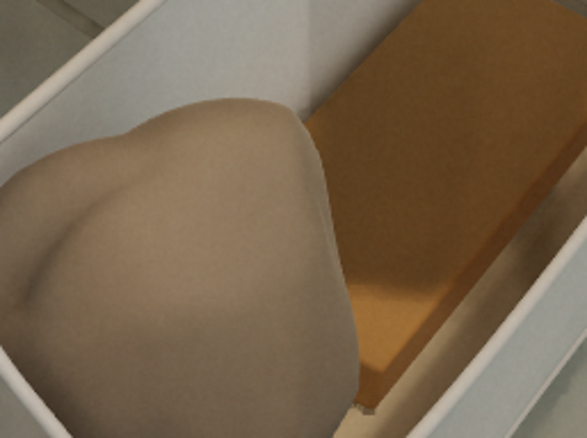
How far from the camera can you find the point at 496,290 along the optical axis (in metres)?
0.92

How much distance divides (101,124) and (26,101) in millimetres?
50

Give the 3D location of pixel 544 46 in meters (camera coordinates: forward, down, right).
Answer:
(0.949, -0.056, 0.082)

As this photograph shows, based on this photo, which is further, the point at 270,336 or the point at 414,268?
the point at 414,268

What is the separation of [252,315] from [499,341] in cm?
13.3

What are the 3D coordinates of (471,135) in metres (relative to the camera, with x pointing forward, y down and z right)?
(0.916, -0.026, 0.056)

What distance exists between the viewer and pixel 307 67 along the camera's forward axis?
90.8 cm

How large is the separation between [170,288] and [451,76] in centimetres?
24.9

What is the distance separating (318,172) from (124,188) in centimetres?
5.4

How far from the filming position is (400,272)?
2.858 ft

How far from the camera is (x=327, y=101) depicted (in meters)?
0.92

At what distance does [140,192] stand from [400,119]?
0.22m

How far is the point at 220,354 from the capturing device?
721 millimetres

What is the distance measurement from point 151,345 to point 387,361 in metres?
0.15

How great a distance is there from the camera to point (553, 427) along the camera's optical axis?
1249 mm

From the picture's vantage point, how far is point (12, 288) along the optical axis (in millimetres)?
733

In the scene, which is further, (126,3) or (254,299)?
(126,3)

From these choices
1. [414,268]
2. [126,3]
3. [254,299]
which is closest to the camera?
[254,299]

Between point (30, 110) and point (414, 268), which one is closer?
point (30, 110)

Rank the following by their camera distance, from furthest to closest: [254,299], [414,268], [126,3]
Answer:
[126,3] → [414,268] → [254,299]

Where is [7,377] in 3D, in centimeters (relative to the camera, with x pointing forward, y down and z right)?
(71.2, 3.9, -7.0)

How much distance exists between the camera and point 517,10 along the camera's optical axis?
96.0cm

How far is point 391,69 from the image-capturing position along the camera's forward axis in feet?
3.06
